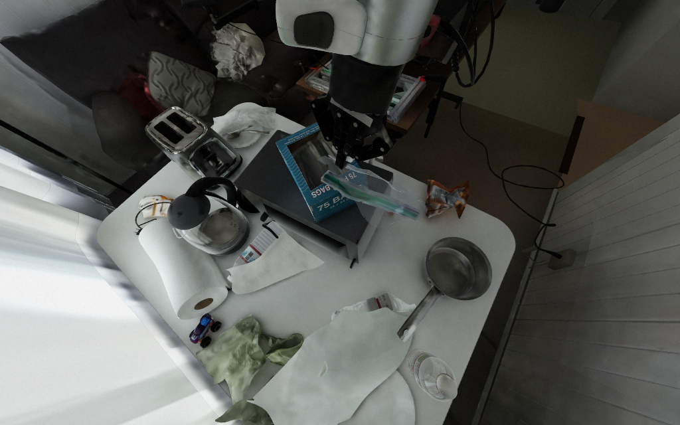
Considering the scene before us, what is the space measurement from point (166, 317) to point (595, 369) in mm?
1314

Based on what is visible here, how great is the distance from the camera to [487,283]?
515 mm

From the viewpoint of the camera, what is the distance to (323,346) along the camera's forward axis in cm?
38.6

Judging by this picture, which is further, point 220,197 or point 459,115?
point 459,115

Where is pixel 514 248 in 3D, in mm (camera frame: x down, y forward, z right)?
(100, 619, 492)

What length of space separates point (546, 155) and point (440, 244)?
165.5 cm

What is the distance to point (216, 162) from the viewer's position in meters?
0.75

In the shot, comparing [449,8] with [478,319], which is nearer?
[478,319]

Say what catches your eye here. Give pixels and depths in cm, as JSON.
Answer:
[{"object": "white napkin", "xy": [279, 262], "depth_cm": 64.9}, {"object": "large pale sheet", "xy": [353, 350], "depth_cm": 43.4}, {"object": "water bottle", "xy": [445, 385], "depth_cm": 35.2}, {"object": "silver toaster", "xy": [198, 144], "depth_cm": 66.9}, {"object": "clear plastic bag", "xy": [371, 195], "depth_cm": 34.9}]

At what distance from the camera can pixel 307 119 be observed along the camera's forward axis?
77.78 inches

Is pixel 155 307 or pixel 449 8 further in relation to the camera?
pixel 449 8

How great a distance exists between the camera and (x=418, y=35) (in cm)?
17.9

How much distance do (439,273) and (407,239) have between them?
126 millimetres

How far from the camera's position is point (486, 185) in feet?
5.02

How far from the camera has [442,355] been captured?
1.733ft

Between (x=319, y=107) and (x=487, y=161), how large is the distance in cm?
173.9

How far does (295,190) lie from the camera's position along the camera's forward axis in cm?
52.5

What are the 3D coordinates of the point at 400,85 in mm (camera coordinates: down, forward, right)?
(-578, 996, 273)
